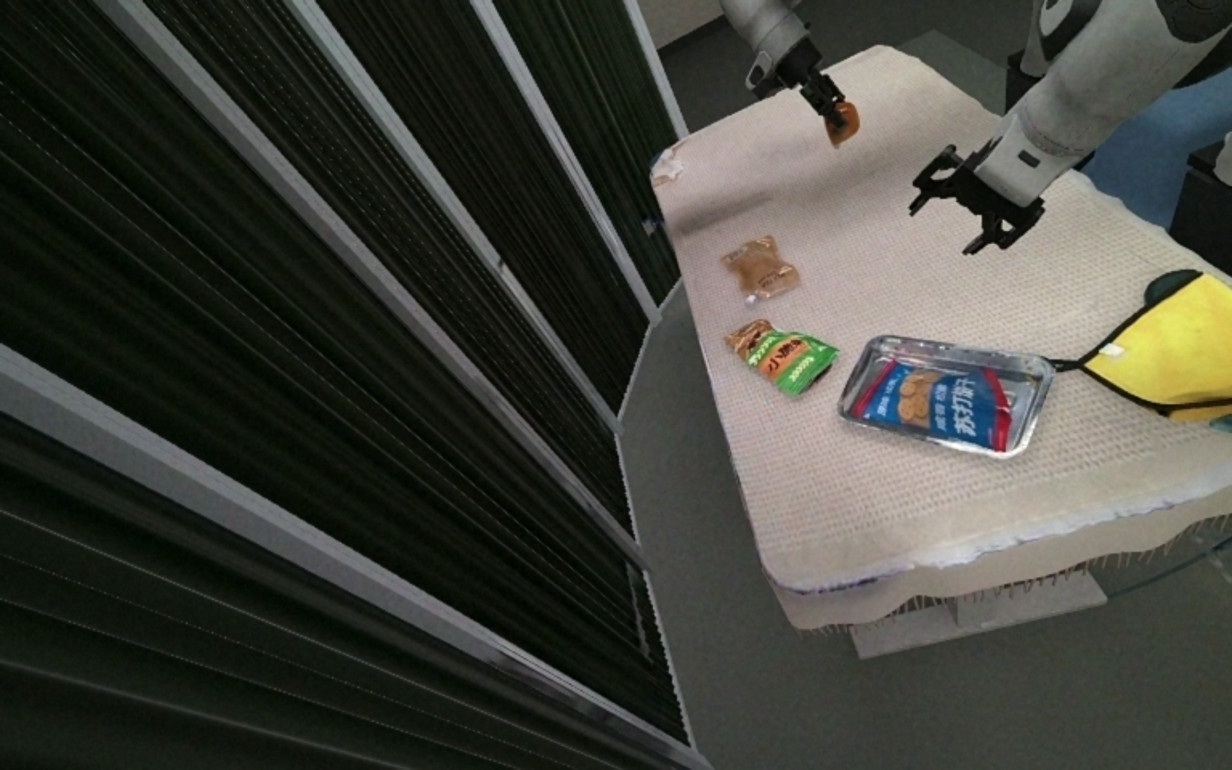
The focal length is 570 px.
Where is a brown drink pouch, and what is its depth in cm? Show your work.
Location: (754, 279)
Opposite edges: (738, 285), (781, 256)
Size in the image = √((781 - 738)² + (285 - 256)²) = 52 px
Real size ≈ 10.4 cm
Depth = focal length · real size / size in the image = 570 · 10.4 / 52 = 114.0 cm
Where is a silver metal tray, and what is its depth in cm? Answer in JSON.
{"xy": [1024, 382], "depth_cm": 79.0}
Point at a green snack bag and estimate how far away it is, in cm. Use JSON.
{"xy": [769, 352], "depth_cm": 99.5}
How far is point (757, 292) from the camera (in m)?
1.122
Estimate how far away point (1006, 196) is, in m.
0.585
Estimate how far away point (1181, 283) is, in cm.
75.8
